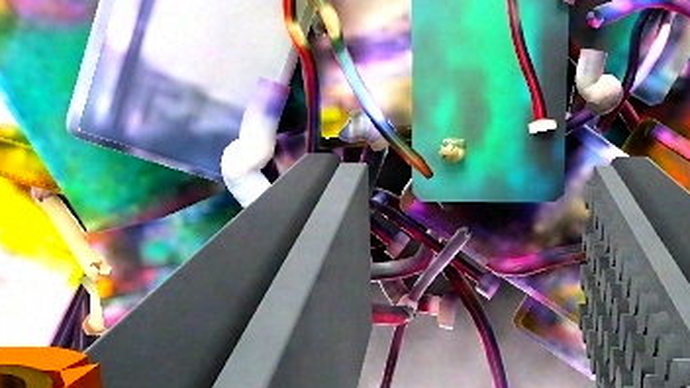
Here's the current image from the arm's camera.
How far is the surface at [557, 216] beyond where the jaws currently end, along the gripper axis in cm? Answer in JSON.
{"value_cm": 0.8}

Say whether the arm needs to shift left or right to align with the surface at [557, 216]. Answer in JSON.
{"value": "right"}

